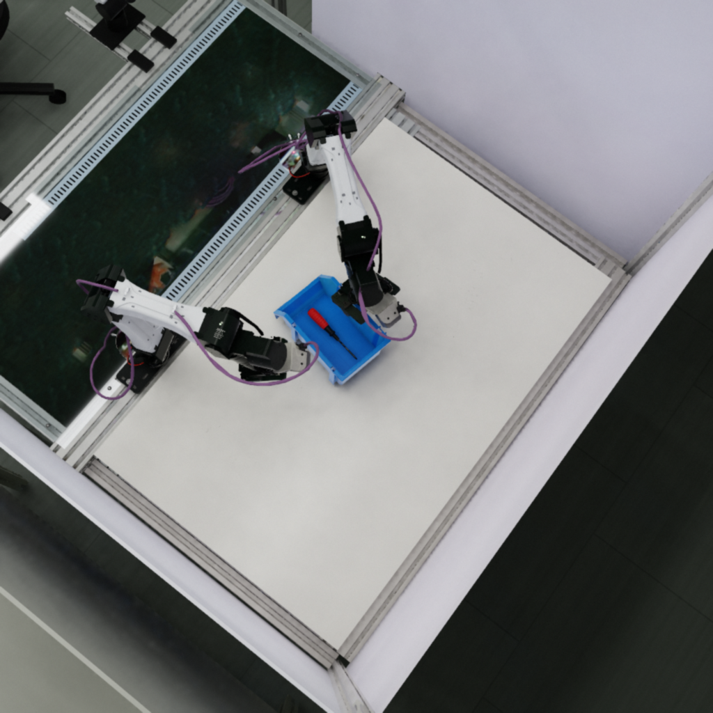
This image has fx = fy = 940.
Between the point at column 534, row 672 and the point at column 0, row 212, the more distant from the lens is the point at column 534, row 672.
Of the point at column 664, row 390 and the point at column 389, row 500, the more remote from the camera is the point at column 664, row 390.
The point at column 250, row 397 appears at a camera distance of 7 feet.
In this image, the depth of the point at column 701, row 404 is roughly 10 feet.
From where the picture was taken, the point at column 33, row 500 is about 9 feet away.
